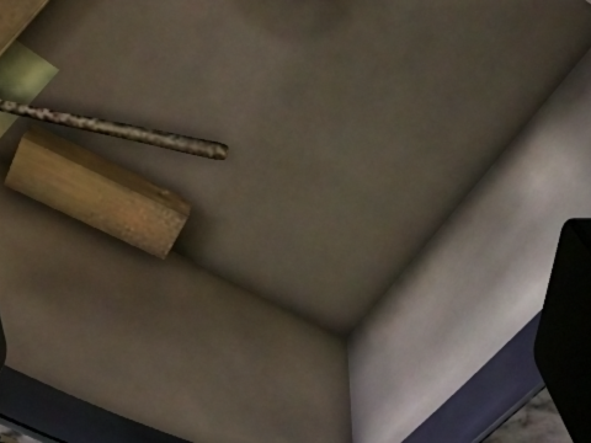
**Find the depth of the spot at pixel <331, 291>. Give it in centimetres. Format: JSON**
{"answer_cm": 33.7}

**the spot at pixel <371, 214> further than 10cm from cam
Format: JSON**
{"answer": true}

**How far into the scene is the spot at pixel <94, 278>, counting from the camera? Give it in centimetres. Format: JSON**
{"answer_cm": 29.0}

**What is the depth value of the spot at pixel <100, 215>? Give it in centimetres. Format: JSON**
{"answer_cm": 30.2}

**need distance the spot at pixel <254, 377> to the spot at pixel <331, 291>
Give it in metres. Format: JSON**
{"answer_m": 0.063}

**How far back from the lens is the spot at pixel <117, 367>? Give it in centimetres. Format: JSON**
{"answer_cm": 26.6}

